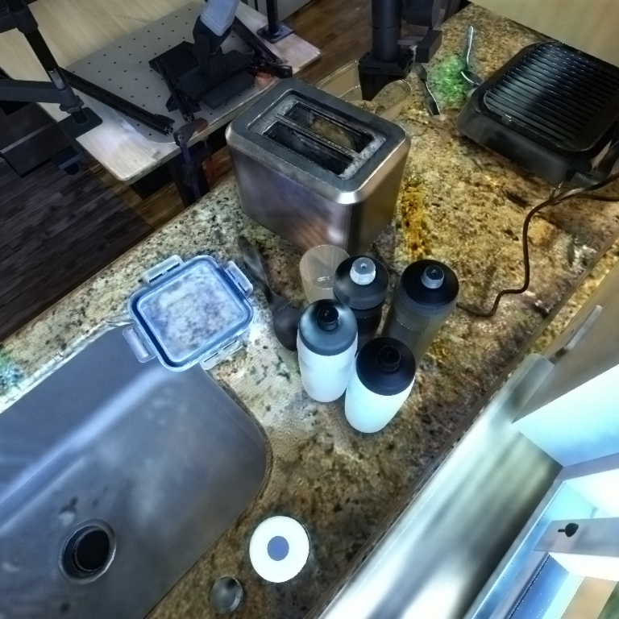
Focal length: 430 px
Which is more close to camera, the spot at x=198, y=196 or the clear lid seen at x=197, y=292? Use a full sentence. Depth-wise, of the spot at x=198, y=196 and the clear lid seen at x=197, y=292, the nearer is the clear lid seen at x=197, y=292.
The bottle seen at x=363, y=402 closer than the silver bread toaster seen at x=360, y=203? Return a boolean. True
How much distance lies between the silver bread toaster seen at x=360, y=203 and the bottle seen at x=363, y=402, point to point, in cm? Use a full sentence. In the real scene, the silver bread toaster seen at x=360, y=203 and the bottle seen at x=363, y=402 are separated by 28.1 cm, point to point.
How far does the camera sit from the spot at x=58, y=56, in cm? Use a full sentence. The spot at x=58, y=56 appears at a camera distance of 121.3 cm.
